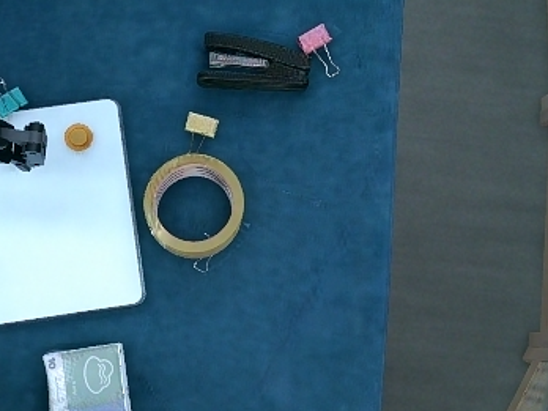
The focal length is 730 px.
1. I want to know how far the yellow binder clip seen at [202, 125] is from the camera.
roughly 77.0 cm
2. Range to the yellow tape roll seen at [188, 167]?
roughly 73.0 cm
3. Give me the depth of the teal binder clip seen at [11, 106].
roughly 75.0 cm
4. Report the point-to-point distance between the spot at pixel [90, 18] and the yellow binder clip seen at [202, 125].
roughly 17.4 cm
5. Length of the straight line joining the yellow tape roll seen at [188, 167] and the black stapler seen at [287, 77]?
roughly 14.4 cm
